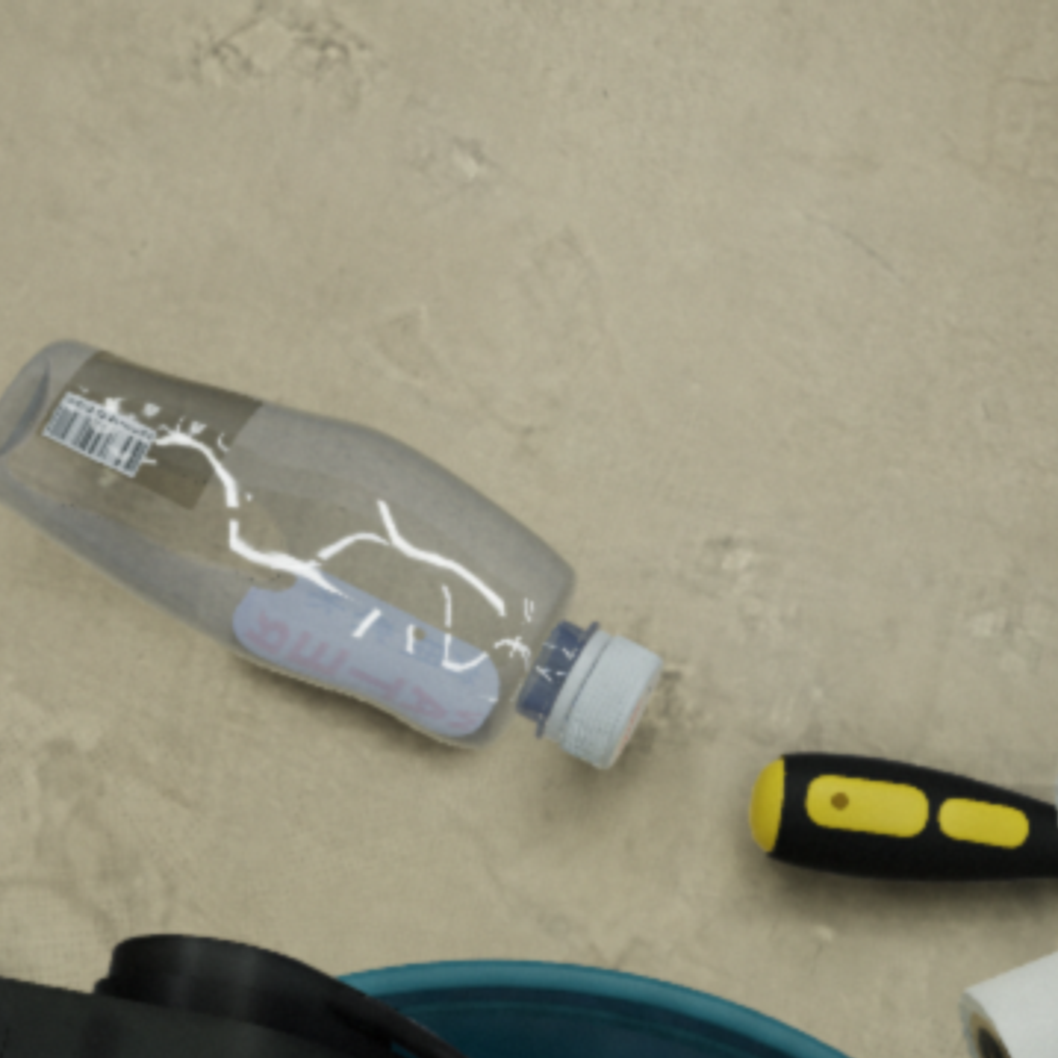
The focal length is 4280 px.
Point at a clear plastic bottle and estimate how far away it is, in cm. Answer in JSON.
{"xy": [440, 573], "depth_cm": 104.4}
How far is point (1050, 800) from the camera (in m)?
1.088
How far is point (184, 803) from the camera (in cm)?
108.5
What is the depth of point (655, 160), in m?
1.137
